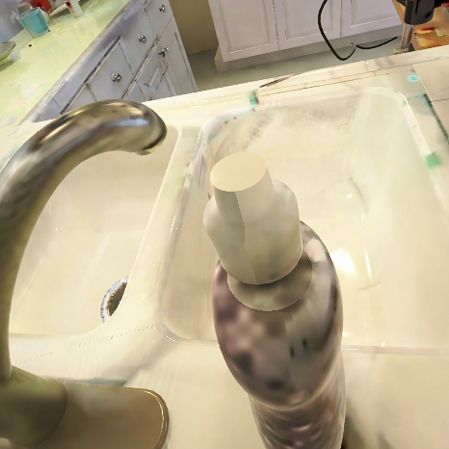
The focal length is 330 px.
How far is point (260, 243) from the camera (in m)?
0.080
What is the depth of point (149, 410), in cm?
27.6
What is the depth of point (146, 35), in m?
1.433
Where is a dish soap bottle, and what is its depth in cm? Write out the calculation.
Position in the image: (279, 281)
Opposite edges: (212, 307), (341, 295)
Apparent size = sqrt((341 - 212)^2 + (307 - 295)^2) = 130 px
Real size: about 3.9 cm
Depth = focal length * real size / apparent size = 330 * 3.9 / 130 = 9.9 cm
